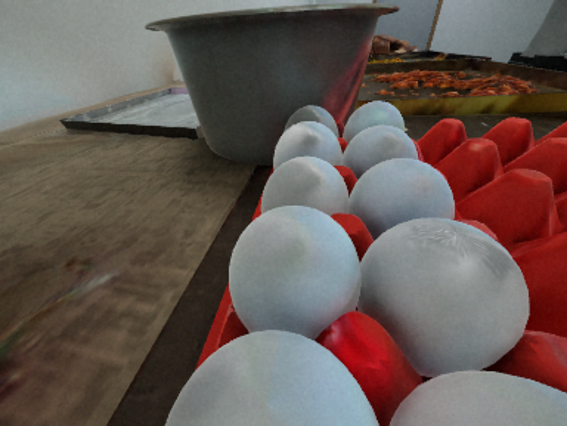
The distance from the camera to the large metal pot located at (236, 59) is 18.1 centimetres.
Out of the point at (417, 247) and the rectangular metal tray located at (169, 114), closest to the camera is the point at (417, 247).
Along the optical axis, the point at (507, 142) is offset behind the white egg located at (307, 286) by 12.6 centimetres.
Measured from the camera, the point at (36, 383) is 9.2 centimetres away.
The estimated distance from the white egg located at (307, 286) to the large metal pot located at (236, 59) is 19.0 centimetres.
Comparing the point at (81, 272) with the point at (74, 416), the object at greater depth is the point at (81, 272).
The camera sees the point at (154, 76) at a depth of 98.3 centimetres.
